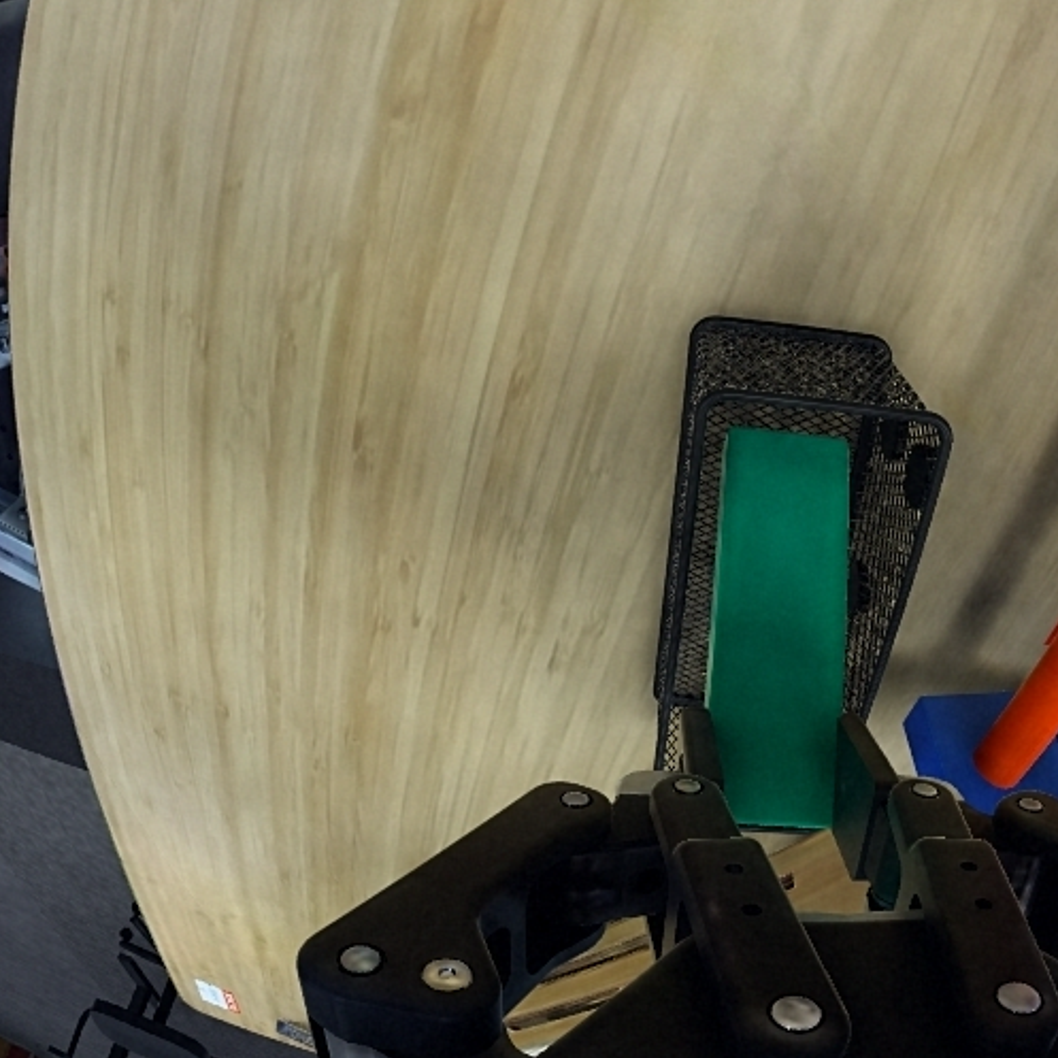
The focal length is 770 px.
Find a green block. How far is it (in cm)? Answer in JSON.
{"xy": [784, 680], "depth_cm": 16.3}
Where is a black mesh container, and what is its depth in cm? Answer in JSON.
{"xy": [873, 411], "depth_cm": 16.0}
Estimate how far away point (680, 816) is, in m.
0.113
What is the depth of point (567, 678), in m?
0.291
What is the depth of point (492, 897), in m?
0.093
